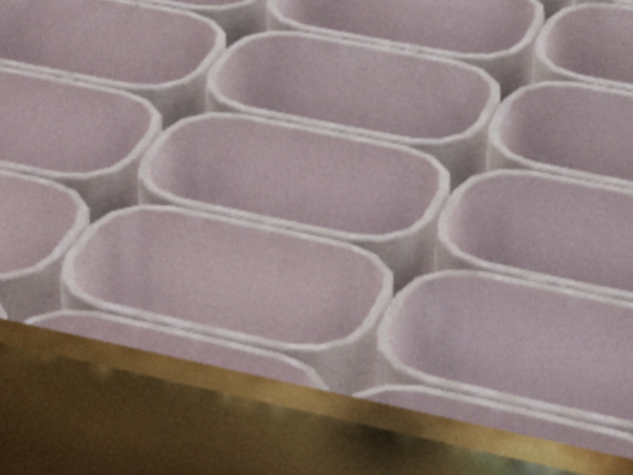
**I'd like the distance from the camera to pixel (x=571, y=356). Measure in cm. Tell me briefly.**
Maybe 32.5 centimetres.

**Could you work out the distance between pixel (x=571, y=356) and pixel (x=388, y=33)? Measure in cm. Tell me briefly.**
approx 10.0 centimetres

**i need the depth for pixel (x=432, y=411)
Measure in cm. Tell me briefly.**
I'd say 30.2 centimetres.

